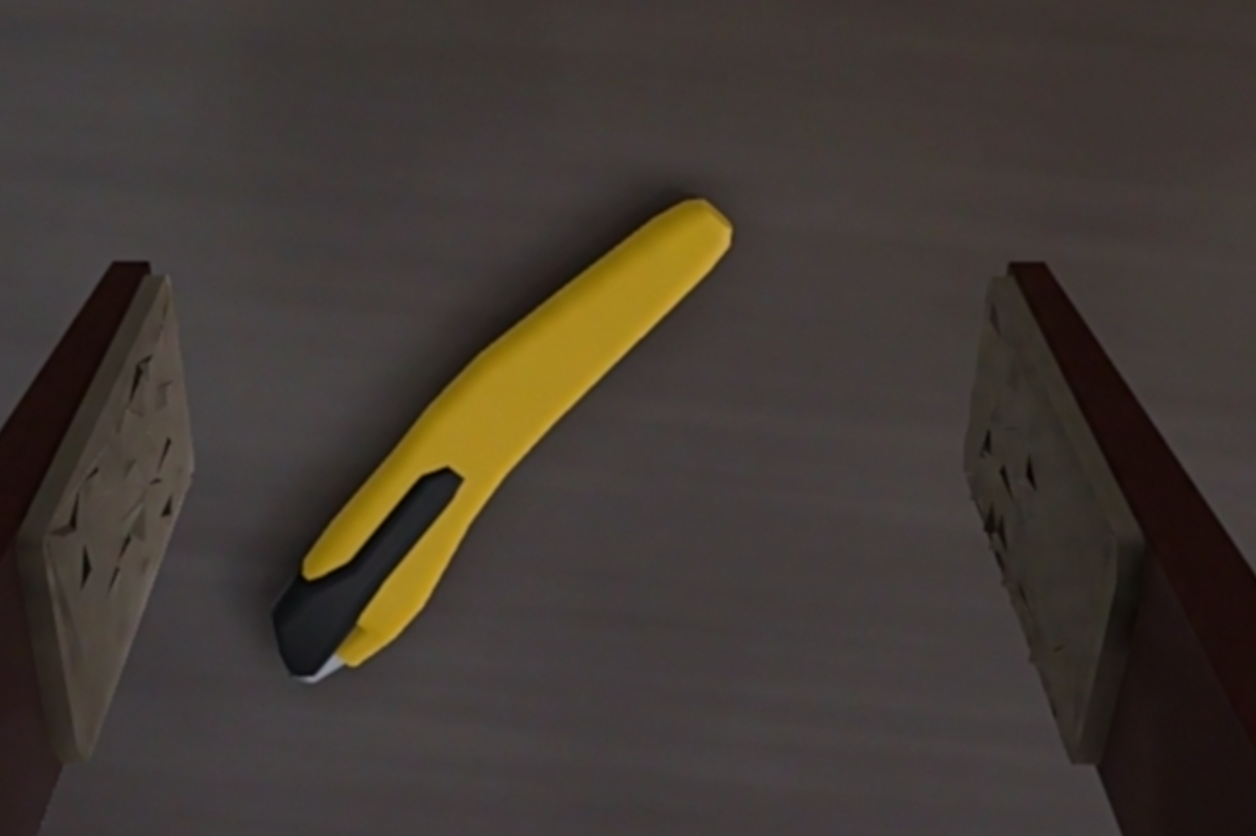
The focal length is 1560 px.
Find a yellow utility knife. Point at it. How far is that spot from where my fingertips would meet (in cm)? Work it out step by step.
Where the fingertips would meet: pixel (578, 372), depth: about 15.0 cm
Yellow utility knife: pixel (407, 491), depth: about 24.1 cm
Forward = object depth - fingertip depth = 24.1 - 15.0 = 9.1 cm
Right of the fingertips: about -2.6 cm
Down from the fingertips: about 2.8 cm
Total distance = sqrt(forward^2 + right^2 + down^2) = sqrt(9.1^2 + (-2.6)^2 + 2.8^2) = 9.9 cm
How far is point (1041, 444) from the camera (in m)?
0.128
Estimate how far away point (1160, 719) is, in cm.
10.8
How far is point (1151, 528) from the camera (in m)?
0.111
